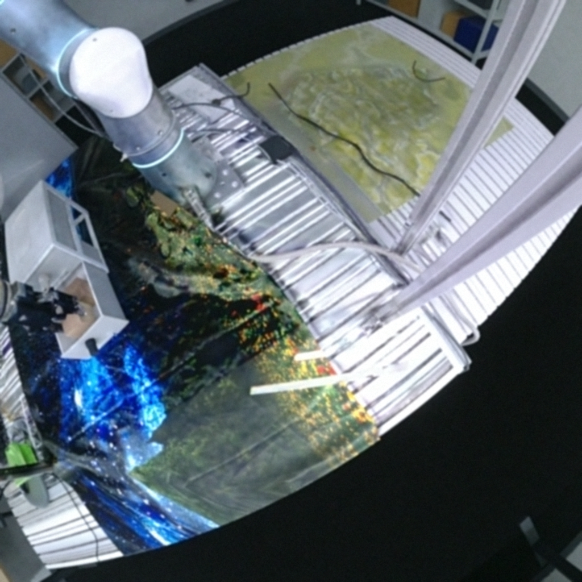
Q: the white drawer cabinet @ <57, 253> further from lens than the surface at <396, 195>
[A] No
[B] Yes
A: A
Q: Determine whether the surface at <396, 573> or the surface at <429, 208> is closer to the camera.
[A] the surface at <429, 208>
[B] the surface at <396, 573>
A: A
Q: Say the depth of the surface at <263, 228>.
[A] 5.5 inches
[B] 24.2 inches
[C] 2.6 inches
[D] 11.5 inches
A: B
Q: I need the actual distance from the surface at <208, 558> to the white drawer cabinet @ <57, 253>, not the on-screen one.
[A] 63.9 inches
[B] 175.3 inches
[C] 105.8 inches
A: A
Q: Checking: how far is the surface at <116, 527> from my camera right now?
[A] 19.2 inches
[B] 13.3 inches
[C] 9.2 inches
A: A
